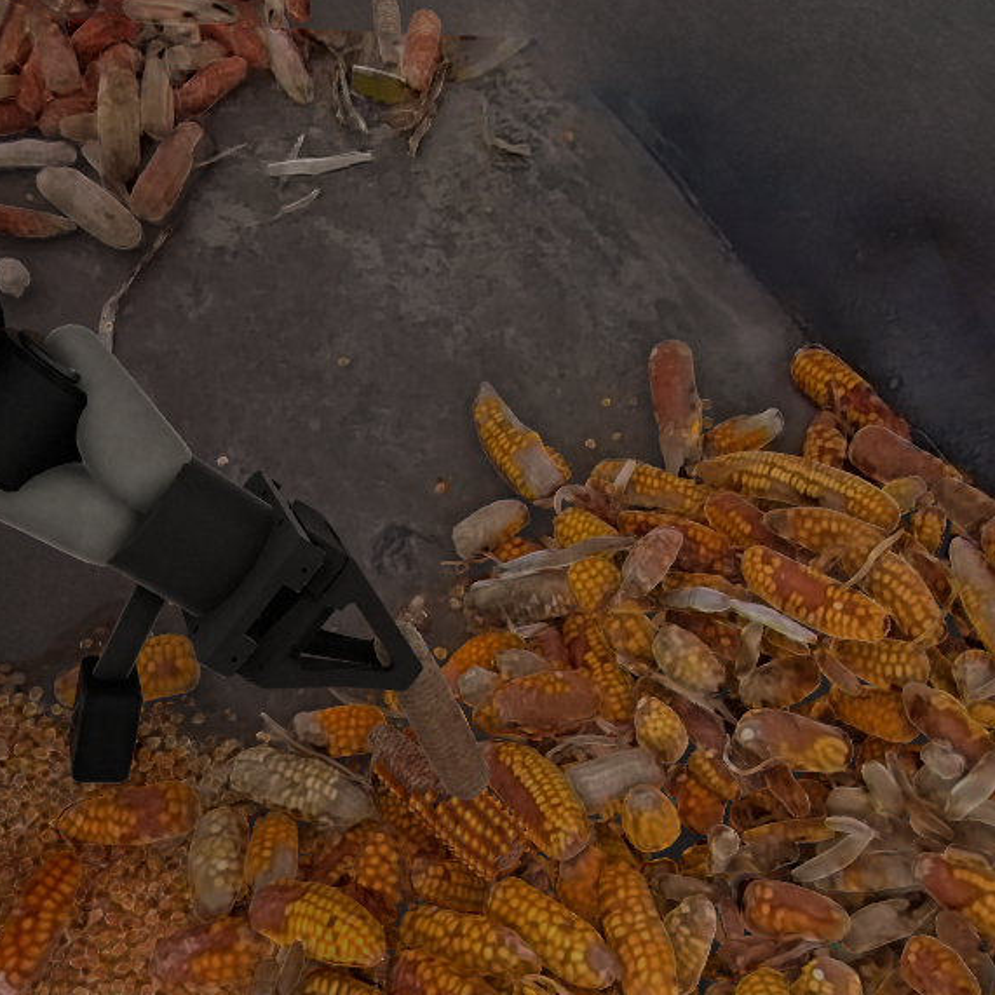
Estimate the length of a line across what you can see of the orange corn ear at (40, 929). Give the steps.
Real size ≈ 2.9 cm
Edges: (10, 914), (59, 939)
Size in the image = √((59 - 10)² + (939 - 914)²) = 55 px
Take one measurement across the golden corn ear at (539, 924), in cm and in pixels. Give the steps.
Real size ≈ 8.2 cm
Edges: (491, 888), (614, 980)
Size in the image = √((614 - 491)² + (980 - 888)²) = 154 px
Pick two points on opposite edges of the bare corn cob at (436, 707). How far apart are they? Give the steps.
Real size ≈ 2.4 cm
Edges: (409, 722), (454, 698)
Size in the image = √((454 - 409)² + (722 - 698)²) = 51 px
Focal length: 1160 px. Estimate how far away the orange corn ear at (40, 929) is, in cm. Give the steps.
Distance = focal length · real size / size in the image = 1160 · 2.9 / 55 = 61.2 cm
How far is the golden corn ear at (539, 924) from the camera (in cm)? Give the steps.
Distance = focal length · real size / size in the image = 1160 · 8.2 / 154 = 61.8 cm
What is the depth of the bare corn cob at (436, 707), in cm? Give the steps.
Distance = focal length · real size / size in the image = 1160 · 2.4 / 51 = 54.6 cm
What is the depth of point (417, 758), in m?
0.663
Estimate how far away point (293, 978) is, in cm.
60.9
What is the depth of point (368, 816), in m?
0.684
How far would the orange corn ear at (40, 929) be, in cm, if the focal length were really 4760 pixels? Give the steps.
Distance = focal length · real size / size in the image = 4760 · 2.9 / 55 = 251.0 cm
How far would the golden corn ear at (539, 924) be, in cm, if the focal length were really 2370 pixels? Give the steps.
Distance = focal length · real size / size in the image = 2370 · 8.2 / 154 = 126.2 cm
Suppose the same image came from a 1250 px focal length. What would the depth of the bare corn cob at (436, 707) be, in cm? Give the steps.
Distance = focal length · real size / size in the image = 1250 · 2.4 / 51 = 58.8 cm
